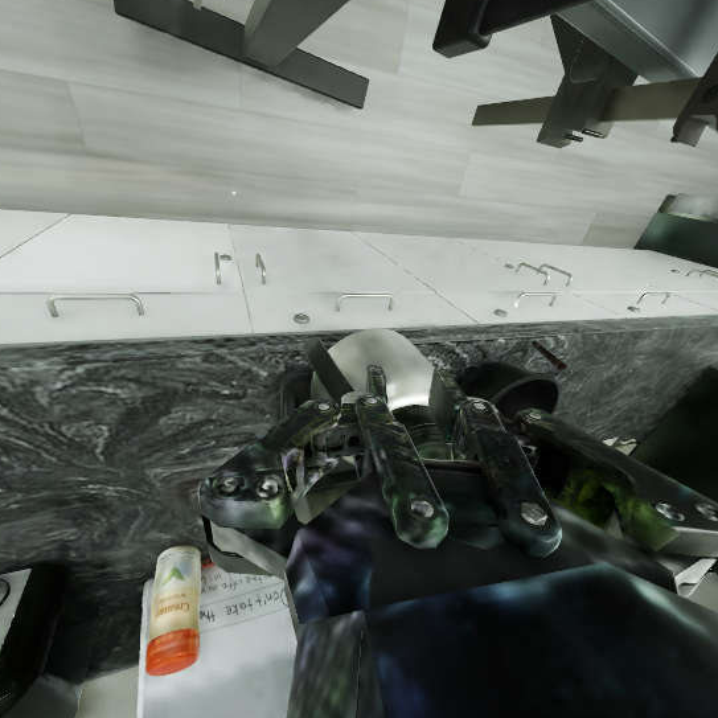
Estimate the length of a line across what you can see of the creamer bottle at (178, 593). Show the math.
True size ≈ 7.7 cm
Edges: (152, 592), (200, 595)
Apparent size = √((200 - 152)² + (595 - 592)²) = 48 px
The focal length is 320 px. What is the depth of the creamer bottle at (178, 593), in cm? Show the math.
Distance from the camera = focal length · true size / apparent size = 320 · 7.7 / 48 = 51.3 cm
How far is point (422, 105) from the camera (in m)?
1.058
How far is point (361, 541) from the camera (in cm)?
7.2
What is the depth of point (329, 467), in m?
0.125
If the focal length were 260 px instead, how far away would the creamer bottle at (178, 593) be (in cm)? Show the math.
Distance from the camera = focal length · true size / apparent size = 260 · 7.7 / 48 = 41.7 cm
